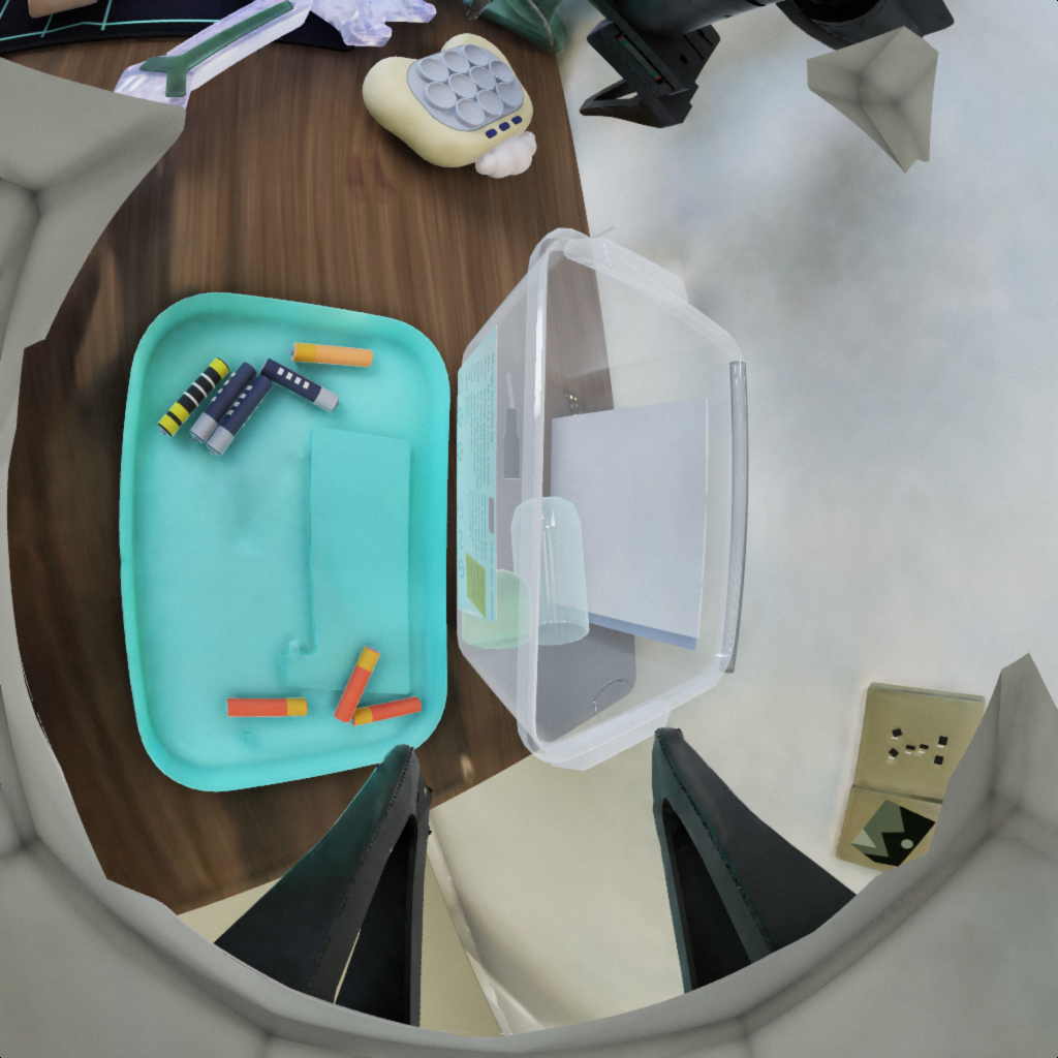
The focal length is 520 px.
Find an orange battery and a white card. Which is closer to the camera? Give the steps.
Orange battery: at (309, 354), depth ≈ 23.1 cm
White card: at (644, 533), depth ≈ 31.1 cm
Comparison: 23.1 < 31.1
Answer: orange battery
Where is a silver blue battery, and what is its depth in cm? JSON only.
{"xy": [285, 381], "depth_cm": 22.5}
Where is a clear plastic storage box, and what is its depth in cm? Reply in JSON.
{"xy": [618, 686], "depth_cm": 26.8}
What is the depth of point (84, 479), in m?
0.173
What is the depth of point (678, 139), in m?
0.298
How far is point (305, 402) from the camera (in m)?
0.241
